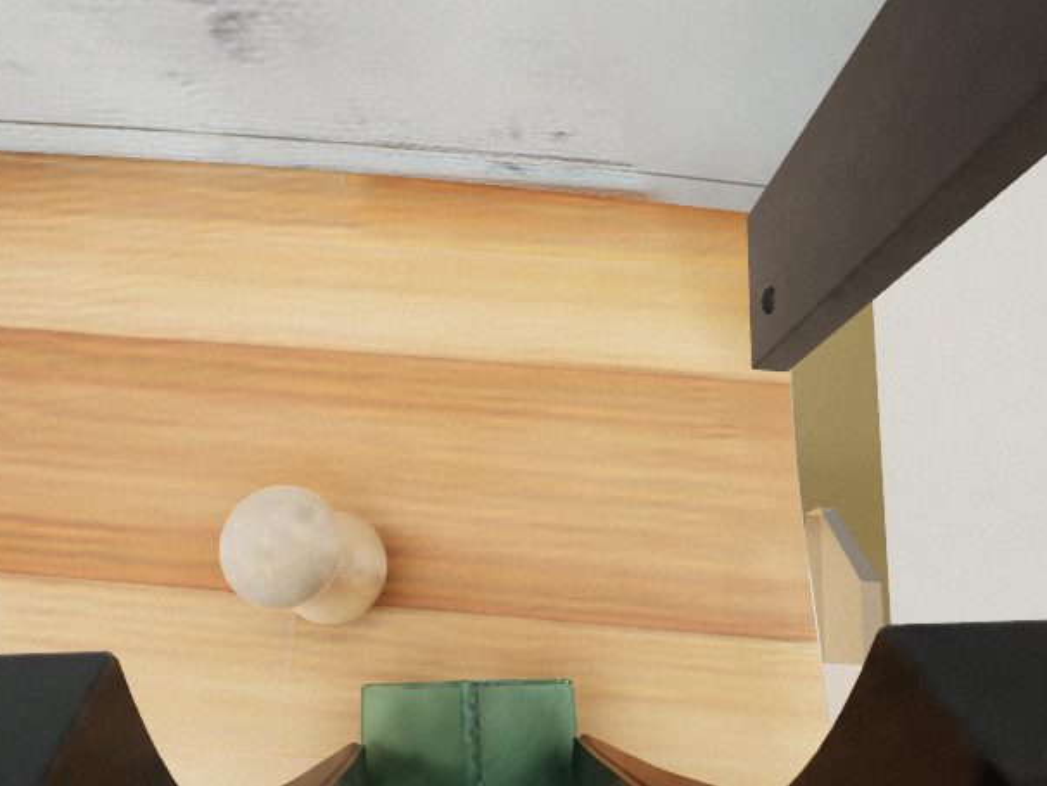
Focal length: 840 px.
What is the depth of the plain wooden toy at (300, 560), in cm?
13.1
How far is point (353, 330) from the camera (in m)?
0.207
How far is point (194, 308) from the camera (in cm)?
21.0
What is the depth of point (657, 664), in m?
0.181
